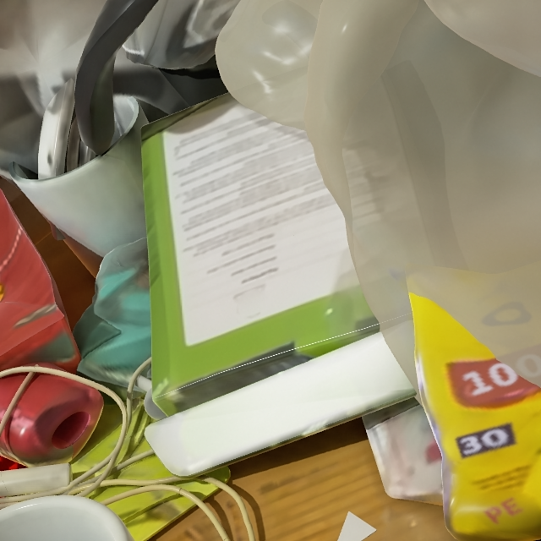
How far does the spot at pixel x=37, y=14 lie from the point of view of this shot, in cm? Digits only.
=> 85.3
Depth-wise, which is further back, the green carton @ x=270, y=302 or the spot at pixel x=2, y=516?
=> green carton @ x=270, y=302
Camera-to-off-white cord @ x=61, y=477 range, in cm? Digits only.
=> 78.0
From where this photo was taken, how far away is the spot at pixel x=489, y=525, in cm? Digits only.
=> 66.2
Please tell me the depth of the white cup @ x=79, y=204 as seen from the camera. [cm] Digits only.
=> 85.8
Identify the one closer to the camera: the spot at pixel x=355, y=304 or the spot at pixel x=46, y=120.
=> spot at pixel x=355, y=304
depth of the spot at pixel x=390, y=352
[cm] Digits only.
=> 72.1
Camera distance of the spot at pixel x=299, y=193, in cm? Digits only.
=> 78.2
